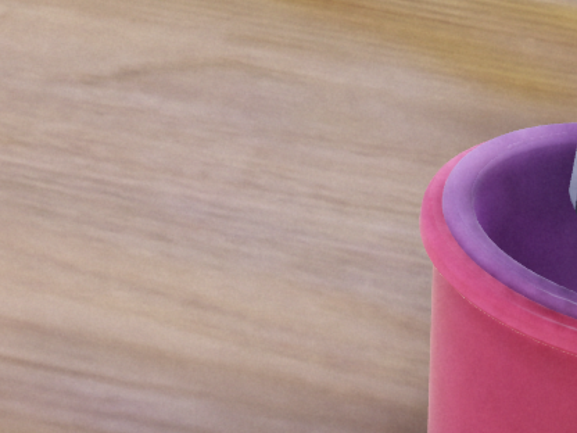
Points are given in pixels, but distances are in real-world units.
How distant is pixel (x=559, y=321) from pixel (x=278, y=415)? Answer: Approx. 2.7 inches.
Is pixel (x=559, y=321) more in the foreground than pixel (x=368, y=311)? Reply YES or NO. Answer: YES.
what is distance of pixel (x=296, y=126) to the camera Answer: Approx. 22.2 inches.
Depth estimate for pixel (x=278, y=415), please. Answer: Approx. 18.7 inches.
please estimate depth for pixel (x=298, y=176) Answer: Approx. 21.5 inches.
What is the depth value of pixel (x=157, y=199)? Answer: Approx. 20.9 inches.
